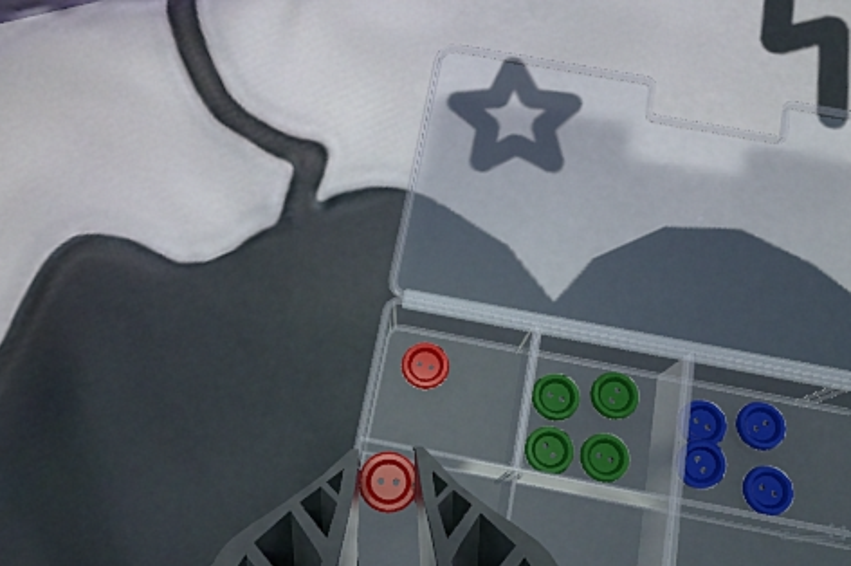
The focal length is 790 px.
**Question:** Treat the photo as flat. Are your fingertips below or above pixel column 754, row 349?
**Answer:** below

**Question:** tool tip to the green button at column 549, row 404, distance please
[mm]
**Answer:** 52 millimetres

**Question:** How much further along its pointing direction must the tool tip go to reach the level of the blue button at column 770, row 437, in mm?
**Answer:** 32 millimetres

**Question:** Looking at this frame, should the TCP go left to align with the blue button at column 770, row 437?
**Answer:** no

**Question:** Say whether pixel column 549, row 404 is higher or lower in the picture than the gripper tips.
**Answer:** higher

